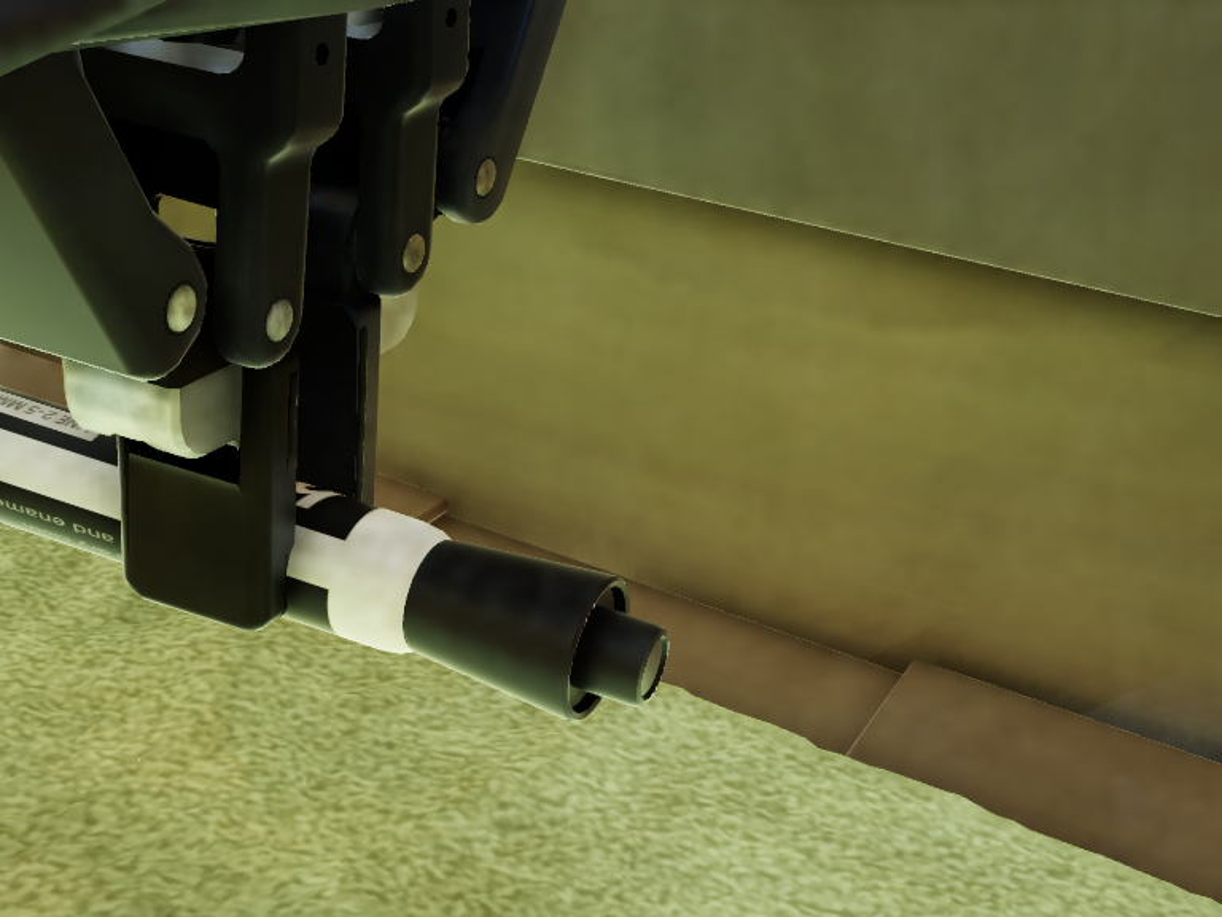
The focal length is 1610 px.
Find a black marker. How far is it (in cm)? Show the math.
Location: (376, 554)
Edge pixels: (332, 633), (374, 506)
Span in pixels = sqrt((374 - 332)^2 + (633 - 506)^2) = 134 px
Real span ≈ 1.7 cm
Depth = focal length * real span / span in pixels = 1610 * 1.7 / 134 = 20.4 cm
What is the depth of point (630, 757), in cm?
25.4
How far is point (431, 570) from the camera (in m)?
0.197
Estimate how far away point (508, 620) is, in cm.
19.1
